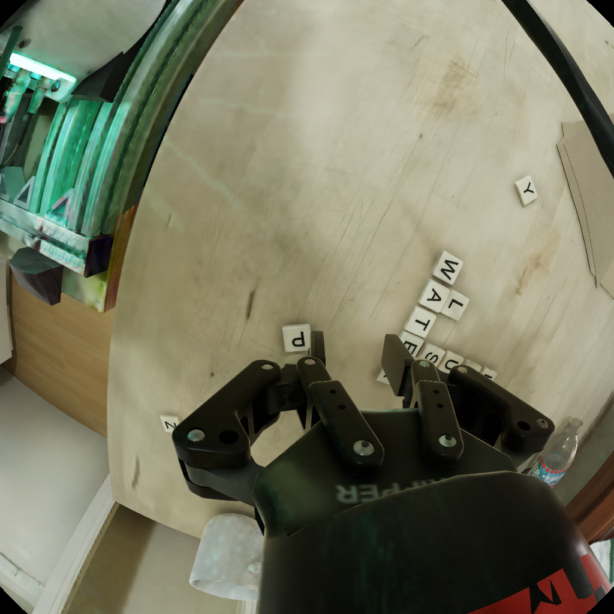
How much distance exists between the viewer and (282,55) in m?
0.141

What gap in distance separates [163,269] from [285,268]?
0.293 ft

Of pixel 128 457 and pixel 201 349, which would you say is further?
pixel 128 457

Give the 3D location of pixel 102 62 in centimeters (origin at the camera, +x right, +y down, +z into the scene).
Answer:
(-17.5, -20.9, 13.4)

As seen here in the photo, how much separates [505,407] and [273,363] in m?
0.099

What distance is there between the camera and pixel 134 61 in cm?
15.6

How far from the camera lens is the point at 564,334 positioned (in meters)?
0.204

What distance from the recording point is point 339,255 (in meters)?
0.185

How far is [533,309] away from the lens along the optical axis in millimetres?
196

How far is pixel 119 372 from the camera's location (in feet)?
0.703

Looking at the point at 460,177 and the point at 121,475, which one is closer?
the point at 460,177

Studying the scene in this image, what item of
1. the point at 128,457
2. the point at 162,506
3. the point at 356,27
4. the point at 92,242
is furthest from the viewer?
the point at 162,506

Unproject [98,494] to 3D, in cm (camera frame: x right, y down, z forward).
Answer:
(-115.5, 103.9, 104.3)

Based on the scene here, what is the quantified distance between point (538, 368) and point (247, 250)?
0.288m

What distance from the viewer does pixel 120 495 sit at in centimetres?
27.9

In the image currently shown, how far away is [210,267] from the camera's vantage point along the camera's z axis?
18.7 cm

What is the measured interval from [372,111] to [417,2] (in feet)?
0.407
